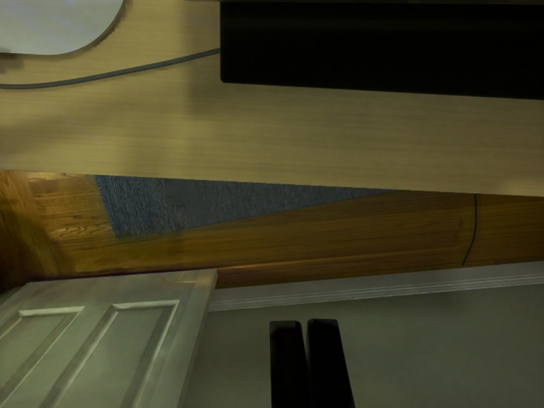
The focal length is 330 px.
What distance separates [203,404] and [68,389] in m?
0.35

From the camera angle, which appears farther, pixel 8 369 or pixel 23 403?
pixel 8 369

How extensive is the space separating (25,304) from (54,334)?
0.909 feet

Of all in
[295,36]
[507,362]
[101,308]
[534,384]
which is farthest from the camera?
[101,308]

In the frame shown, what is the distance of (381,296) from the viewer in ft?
4.22

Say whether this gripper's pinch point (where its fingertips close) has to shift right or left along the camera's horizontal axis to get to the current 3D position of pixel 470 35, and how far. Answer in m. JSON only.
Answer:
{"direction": "right", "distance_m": 0.142}

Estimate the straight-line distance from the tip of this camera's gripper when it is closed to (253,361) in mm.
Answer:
1070

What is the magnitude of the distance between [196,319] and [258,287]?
38.8 cm

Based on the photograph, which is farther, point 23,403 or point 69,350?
point 69,350

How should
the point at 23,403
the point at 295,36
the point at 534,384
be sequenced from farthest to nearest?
the point at 534,384
the point at 23,403
the point at 295,36

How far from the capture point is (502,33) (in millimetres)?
247

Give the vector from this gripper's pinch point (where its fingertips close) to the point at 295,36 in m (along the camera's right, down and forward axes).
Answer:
(0.010, -0.165, 0.162)

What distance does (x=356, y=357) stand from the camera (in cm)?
102.2

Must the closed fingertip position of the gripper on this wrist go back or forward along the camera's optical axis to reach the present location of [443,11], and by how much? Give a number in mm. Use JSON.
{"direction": "forward", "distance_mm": 157}

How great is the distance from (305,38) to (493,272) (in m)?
1.47

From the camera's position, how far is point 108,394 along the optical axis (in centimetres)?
82.5

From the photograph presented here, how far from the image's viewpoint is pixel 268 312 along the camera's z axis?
4.146 feet

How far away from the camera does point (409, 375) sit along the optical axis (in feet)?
3.10

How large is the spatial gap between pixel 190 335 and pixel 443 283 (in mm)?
986

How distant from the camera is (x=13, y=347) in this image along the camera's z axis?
1.01 m

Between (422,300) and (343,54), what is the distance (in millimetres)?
1218

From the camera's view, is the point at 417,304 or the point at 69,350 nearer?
the point at 69,350

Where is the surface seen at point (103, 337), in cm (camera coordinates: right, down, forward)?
(-52.7, 41.8, 102.3)

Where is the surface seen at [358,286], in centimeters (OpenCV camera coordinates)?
(35.4, 33.9, 134.3)

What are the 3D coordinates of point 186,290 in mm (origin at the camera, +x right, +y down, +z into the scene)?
(-320, 326, 1226)

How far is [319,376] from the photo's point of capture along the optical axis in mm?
66

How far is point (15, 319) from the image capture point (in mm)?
1159
